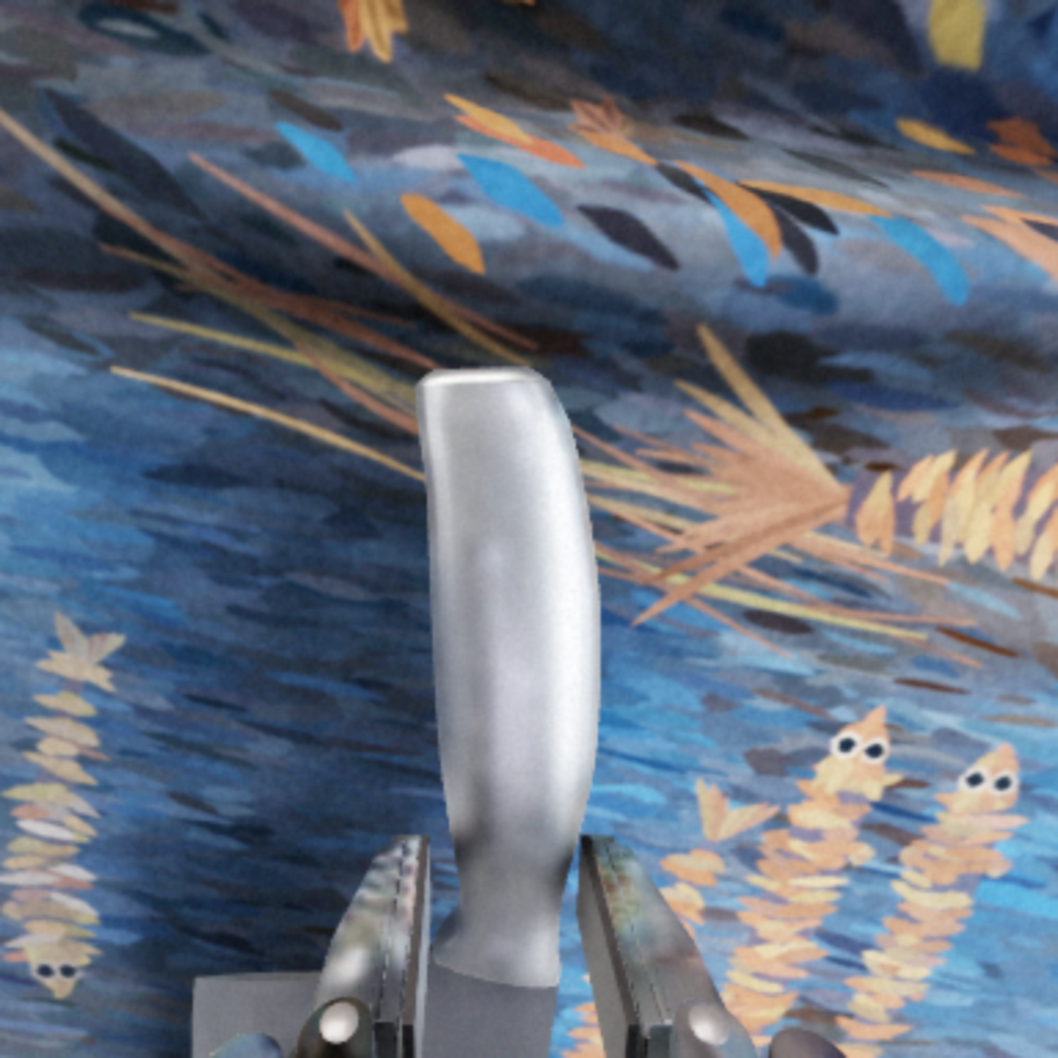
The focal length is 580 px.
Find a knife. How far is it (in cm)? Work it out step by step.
Location: (516, 701)
Edge pixels: (435, 712), (597, 711)
Size in pixels = √((597 − 435)² + (712 − 711)²) = 162 px
Real size ≈ 2.8 cm
Depth = focal length × real size ÷ size in pixels = 580 × 2.8 ÷ 162 = 10.0 cm
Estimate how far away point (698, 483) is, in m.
0.13
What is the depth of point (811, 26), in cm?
10.2
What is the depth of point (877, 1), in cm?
9.9
